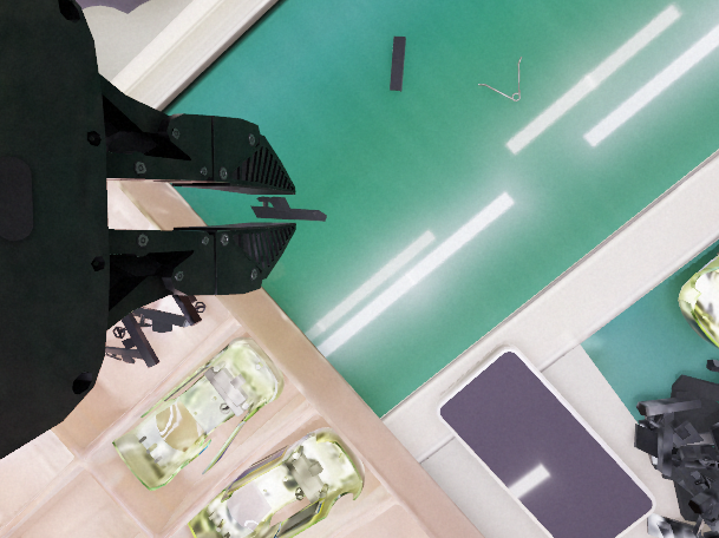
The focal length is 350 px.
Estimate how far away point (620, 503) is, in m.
0.25
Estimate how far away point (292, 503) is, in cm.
27.5
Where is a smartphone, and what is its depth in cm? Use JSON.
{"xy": [554, 481], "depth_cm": 25.5}
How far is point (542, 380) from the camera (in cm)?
25.0
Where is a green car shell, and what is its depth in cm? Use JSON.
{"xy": [229, 372], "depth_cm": 26.2}
